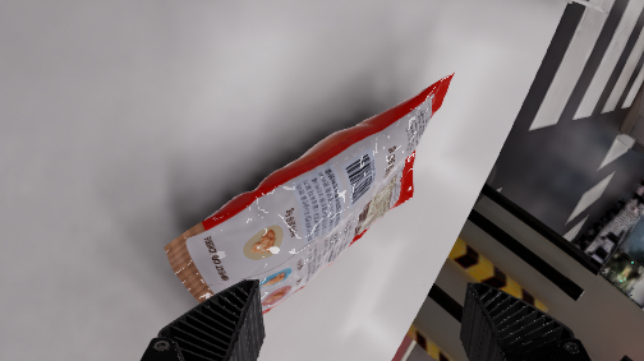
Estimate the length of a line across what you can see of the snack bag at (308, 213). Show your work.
True size ≈ 17.8 cm
Opposite edges: (192, 294), (421, 137)
Size in pixels = √((421 − 192)² + (294 − 137)²) = 278 px
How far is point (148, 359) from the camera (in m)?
0.131
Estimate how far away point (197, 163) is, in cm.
27.1
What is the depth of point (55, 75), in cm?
17.8
